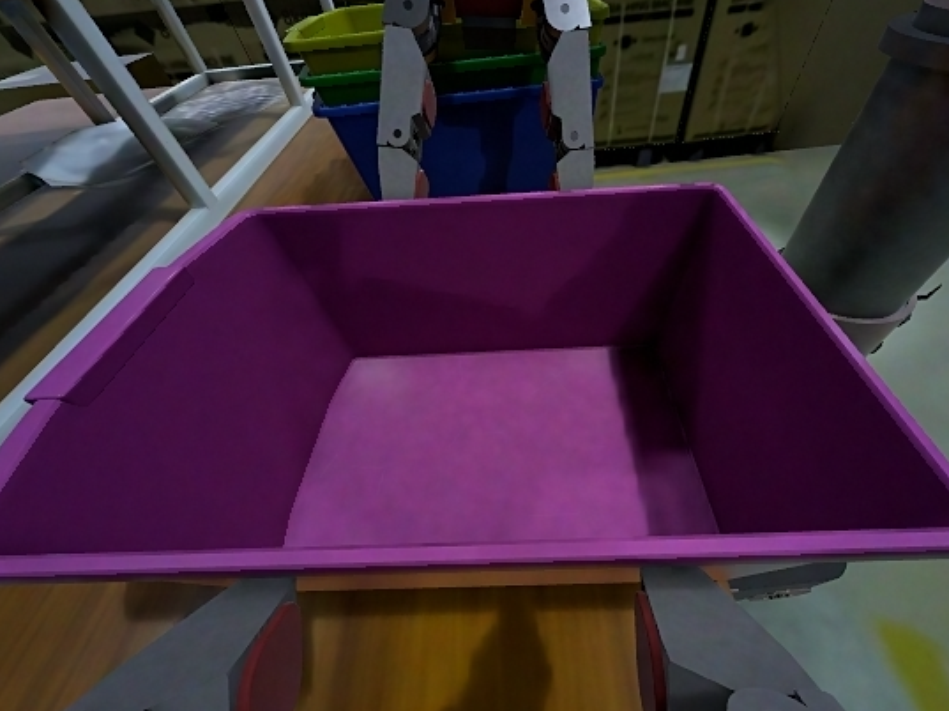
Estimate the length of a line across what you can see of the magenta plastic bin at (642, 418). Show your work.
True size ≈ 33.8 cm
Edges: (26, 401), (878, 376)
Size in pixels = sqrt((878 - 26)^2 + (401 - 376)^2) = 852 px
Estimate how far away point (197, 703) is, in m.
0.076
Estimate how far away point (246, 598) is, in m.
0.106
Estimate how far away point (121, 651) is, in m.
0.217
